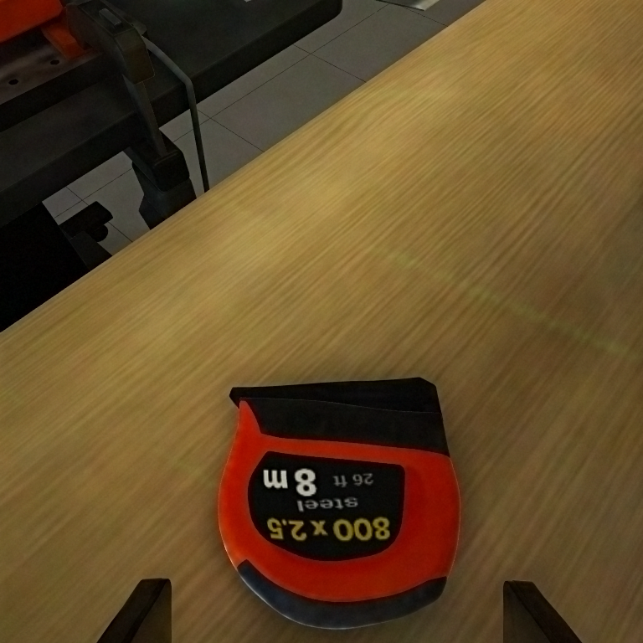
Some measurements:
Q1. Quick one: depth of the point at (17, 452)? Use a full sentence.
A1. The image puts the point at (17, 452) at a depth of 19.8 centimeters.

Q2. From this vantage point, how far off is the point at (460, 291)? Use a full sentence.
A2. In camera coordinates, the point at (460, 291) has a depth of 23.9 centimeters.

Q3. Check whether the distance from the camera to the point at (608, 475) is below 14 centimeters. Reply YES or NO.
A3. NO

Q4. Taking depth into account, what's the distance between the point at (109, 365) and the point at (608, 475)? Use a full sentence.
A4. The actual distance between the point at (109, 365) and the point at (608, 475) is close to 22.0 centimeters.

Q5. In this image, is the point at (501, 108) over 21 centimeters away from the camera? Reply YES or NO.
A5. YES

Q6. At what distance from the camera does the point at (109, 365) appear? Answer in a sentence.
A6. The distance between the camera and the point at (109, 365) comes out to 21.8 centimeters.

